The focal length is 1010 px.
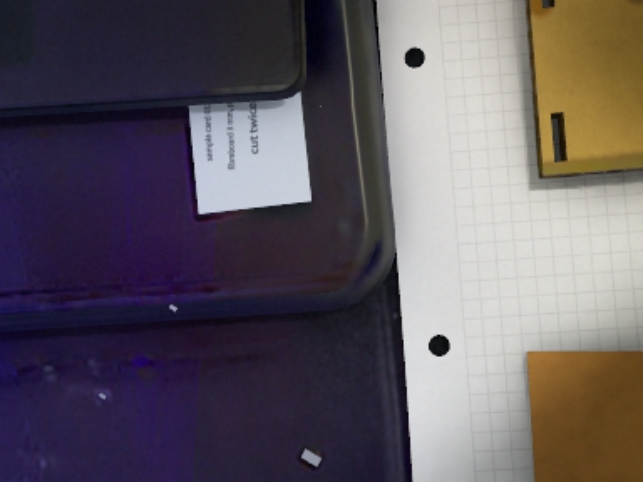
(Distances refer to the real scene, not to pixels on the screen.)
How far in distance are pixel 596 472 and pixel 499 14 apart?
12.7cm

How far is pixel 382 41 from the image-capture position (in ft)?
0.931

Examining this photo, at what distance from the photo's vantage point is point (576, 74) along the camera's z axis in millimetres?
266

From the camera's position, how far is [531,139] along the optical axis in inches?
10.89

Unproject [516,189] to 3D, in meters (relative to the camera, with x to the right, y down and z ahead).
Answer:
(0.054, -0.014, 0.276)

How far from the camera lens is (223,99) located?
0.868 feet

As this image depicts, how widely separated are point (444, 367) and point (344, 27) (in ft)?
0.314

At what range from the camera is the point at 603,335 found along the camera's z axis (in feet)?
0.886

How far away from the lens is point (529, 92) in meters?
0.277

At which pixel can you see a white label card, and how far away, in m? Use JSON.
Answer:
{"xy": [257, 134], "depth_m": 0.268}

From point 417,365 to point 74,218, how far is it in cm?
10.1

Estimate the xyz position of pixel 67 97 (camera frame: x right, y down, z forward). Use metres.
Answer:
(-0.066, -0.037, 0.265)

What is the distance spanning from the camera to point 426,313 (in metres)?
0.277

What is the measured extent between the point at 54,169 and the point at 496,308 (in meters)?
0.126

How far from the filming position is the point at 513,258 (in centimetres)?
27.5
